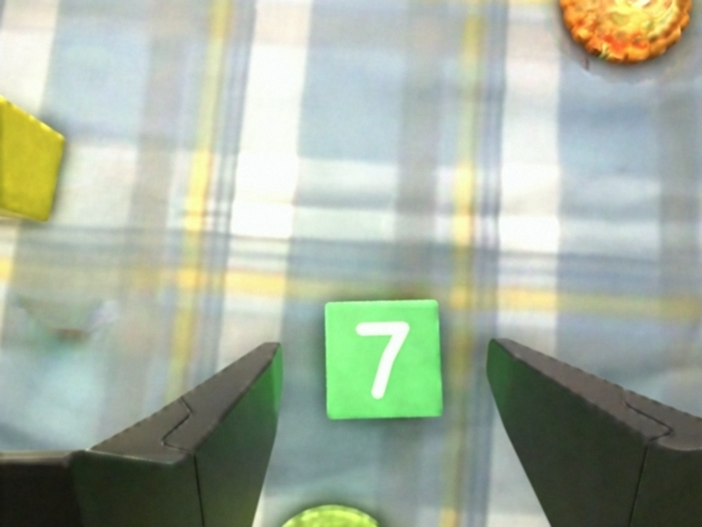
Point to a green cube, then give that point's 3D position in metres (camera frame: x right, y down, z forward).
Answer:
[391, 348], at (0.011, 0.022, 0.118)

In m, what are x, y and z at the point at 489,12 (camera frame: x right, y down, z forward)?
(0.050, -0.091, 0.163)

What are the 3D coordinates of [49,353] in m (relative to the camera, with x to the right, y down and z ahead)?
(-0.098, 0.029, 0.146)

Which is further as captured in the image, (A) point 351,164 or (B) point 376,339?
(A) point 351,164

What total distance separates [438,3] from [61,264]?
159 millimetres

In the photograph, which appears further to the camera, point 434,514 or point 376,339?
point 434,514

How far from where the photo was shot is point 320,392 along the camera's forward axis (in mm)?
146

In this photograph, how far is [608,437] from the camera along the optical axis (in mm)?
68

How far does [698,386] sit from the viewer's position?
14.7 centimetres

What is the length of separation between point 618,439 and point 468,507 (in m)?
0.092

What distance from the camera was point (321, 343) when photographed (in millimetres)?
147

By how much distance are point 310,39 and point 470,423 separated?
0.142 m

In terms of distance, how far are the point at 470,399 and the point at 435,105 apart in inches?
3.96

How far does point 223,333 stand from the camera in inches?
5.80

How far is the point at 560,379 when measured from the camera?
0.082 m

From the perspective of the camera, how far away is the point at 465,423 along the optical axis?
145 millimetres

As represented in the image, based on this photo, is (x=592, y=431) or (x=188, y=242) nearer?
(x=592, y=431)

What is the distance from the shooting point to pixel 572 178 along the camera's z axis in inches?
6.12
